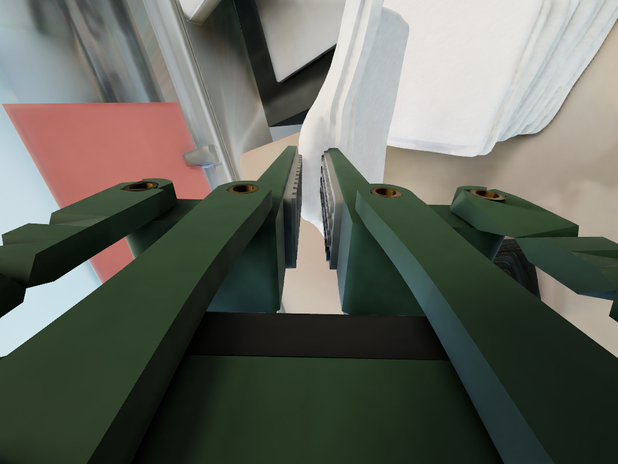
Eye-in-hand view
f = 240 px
The folded white towel located at (534, 110), relative to the gripper: left side or right side? Reply in plain English. Answer: right
Looking at the gripper, is the folded black towel located at (513, 256) off to its left or its right? Reply in plain English. Answer: Right!
Up or down, and how much, to bring the fingers in line with the folded black towel located at (513, 256) in the wrist camera picture? Reply in plain English. Answer: 15.4 cm down in the wrist view.
Forward gap along the gripper's axis between gripper tips and the folded black towel located at (513, 256)? Reply in plain English. Answer: Around 14.9 cm to go.
tcp to the folded white towel located at (534, 110) along the approach axis, how far
Reply in plain English. Answer: 18.9 cm along the approach axis.
